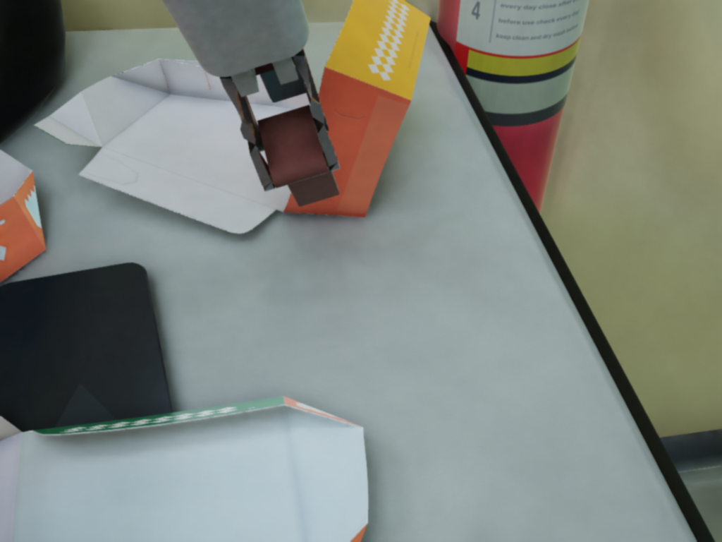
Is the surface at (305, 476) further back in the scene than the surface at (390, 140)? (yes/no)
=> no
distance camera the surface at (706, 166)
(Unit: cm)
=> 89.6 cm
I need to know if the surface at (682, 111) is closer than 60 cm to the camera. (yes/no)
=> no
Of the surface at (644, 48) and the surface at (530, 251), is the latter farther from the camera? (yes/no)
=> no
